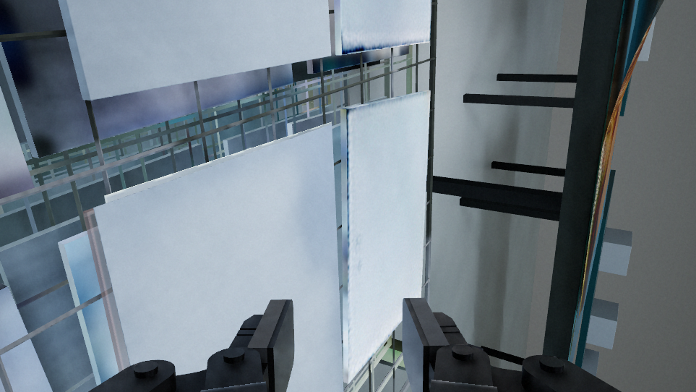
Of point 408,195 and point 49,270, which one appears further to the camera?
point 408,195

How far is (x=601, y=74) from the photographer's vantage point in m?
0.49

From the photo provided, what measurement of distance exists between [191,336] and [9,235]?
12.3cm

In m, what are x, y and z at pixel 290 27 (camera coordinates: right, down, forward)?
(-0.034, -0.098, 0.277)

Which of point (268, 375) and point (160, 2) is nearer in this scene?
point (268, 375)

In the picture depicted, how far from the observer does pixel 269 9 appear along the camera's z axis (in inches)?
10.22

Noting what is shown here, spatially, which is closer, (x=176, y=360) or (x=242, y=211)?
(x=176, y=360)

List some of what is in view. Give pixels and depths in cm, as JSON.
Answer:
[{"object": "white sheet", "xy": [388, 239], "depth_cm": 44.8}, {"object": "brown wavy sheet", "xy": [653, 4], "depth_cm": 48.0}]

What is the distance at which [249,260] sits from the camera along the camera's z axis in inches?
10.57

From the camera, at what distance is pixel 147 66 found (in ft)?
0.66

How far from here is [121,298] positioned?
199 mm

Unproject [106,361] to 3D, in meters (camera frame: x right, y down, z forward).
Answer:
(-0.120, 0.082, 0.234)

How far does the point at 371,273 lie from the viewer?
425 millimetres

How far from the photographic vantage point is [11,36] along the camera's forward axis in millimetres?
160

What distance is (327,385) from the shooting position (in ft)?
1.23

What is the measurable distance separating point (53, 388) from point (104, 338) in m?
0.04

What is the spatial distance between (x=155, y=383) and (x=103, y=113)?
0.509 feet

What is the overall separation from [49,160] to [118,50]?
192 millimetres
